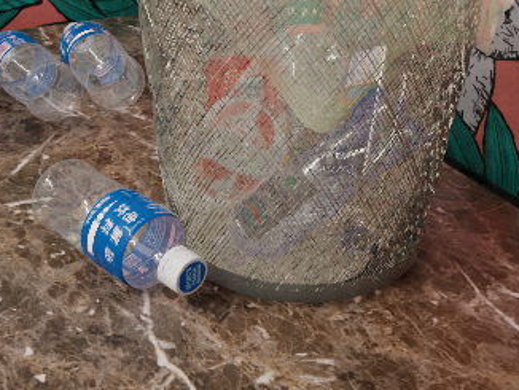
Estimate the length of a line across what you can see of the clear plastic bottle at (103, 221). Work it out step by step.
Actual size ≈ 6.0 cm
Endpoints: (82, 253), (128, 187)
Apparent size = √((128 − 82)² + (253 − 187)²) = 80 px
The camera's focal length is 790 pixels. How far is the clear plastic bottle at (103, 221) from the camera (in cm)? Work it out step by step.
Depth = focal length × actual size ÷ apparent size = 790 × 6.0 ÷ 80 = 59.2 cm
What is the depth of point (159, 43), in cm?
53.4
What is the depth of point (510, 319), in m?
0.61
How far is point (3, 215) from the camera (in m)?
0.67
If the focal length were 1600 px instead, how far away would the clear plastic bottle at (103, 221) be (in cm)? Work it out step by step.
Depth = focal length × actual size ÷ apparent size = 1600 × 6.0 ÷ 80 = 120.0 cm
